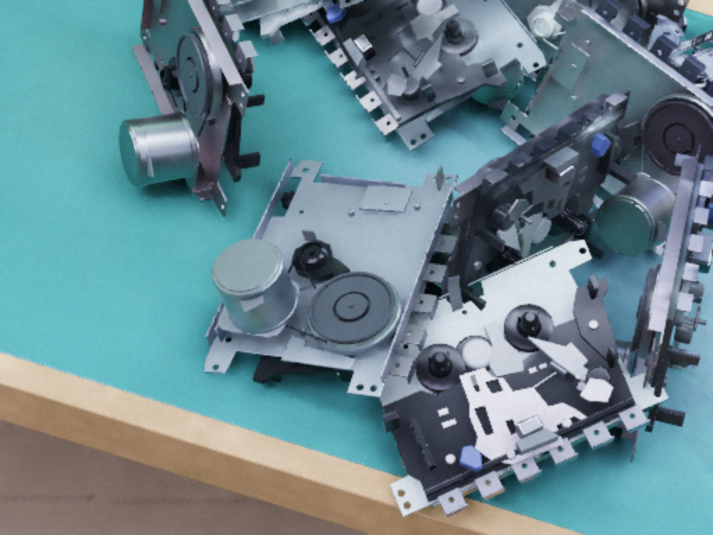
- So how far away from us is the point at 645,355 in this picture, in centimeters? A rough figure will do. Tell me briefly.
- Depth: 57 cm.
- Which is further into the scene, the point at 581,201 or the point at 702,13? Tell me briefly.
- Farther: the point at 702,13
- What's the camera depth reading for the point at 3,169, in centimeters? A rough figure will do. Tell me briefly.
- It's 63 cm away.
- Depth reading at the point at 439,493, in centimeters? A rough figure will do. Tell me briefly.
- Maybe 56 cm.
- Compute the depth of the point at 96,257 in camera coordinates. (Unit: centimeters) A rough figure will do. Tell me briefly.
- 61 cm from the camera.
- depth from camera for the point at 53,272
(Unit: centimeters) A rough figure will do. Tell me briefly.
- I'd say 60 cm.
